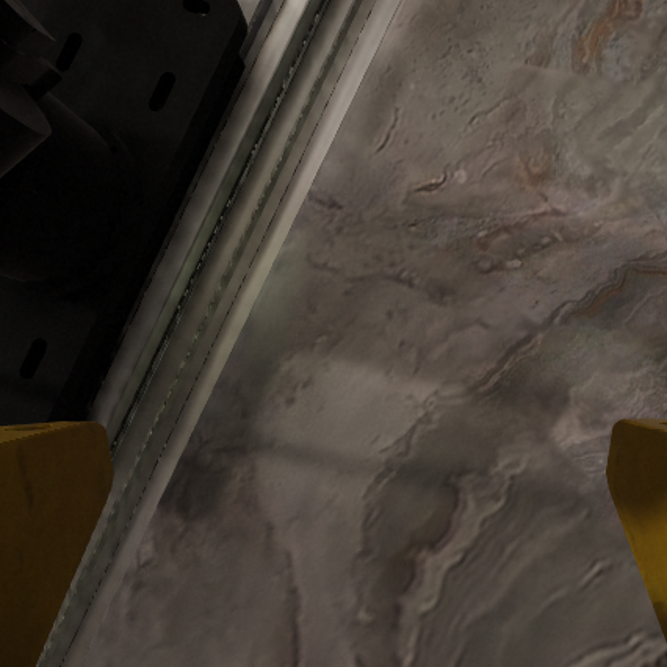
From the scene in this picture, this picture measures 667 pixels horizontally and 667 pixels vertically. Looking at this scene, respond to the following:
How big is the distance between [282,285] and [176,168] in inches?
2.33

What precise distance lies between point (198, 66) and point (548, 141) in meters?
0.138

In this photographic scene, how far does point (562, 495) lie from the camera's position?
0.728 ft

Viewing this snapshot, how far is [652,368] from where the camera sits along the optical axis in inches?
8.73

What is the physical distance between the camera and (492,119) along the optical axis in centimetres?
24.0

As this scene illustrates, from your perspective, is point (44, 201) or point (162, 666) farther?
point (162, 666)

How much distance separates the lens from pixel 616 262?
228 millimetres

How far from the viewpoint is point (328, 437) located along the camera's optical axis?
0.778ft

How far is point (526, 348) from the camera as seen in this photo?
0.229 m

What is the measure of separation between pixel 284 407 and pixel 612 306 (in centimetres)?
13.6

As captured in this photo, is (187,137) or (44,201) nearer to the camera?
(44,201)

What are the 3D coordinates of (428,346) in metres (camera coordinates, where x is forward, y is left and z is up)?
(0.235, -0.038, -0.005)

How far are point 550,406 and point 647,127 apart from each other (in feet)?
0.384

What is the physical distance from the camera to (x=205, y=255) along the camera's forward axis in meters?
0.274

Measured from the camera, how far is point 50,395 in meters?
0.226

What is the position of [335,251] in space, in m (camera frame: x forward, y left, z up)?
(0.244, -0.001, 0.033)

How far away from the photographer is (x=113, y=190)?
0.215 m

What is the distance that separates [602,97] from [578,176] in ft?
0.108

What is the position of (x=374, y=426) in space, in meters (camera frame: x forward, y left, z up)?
(0.235, -0.017, -0.037)

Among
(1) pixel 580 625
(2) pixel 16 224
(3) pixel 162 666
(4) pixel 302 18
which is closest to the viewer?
(2) pixel 16 224

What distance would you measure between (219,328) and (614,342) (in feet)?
0.554

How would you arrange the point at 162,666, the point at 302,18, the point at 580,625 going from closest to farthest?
the point at 580,625 < the point at 162,666 < the point at 302,18

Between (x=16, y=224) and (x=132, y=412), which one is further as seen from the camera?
(x=132, y=412)
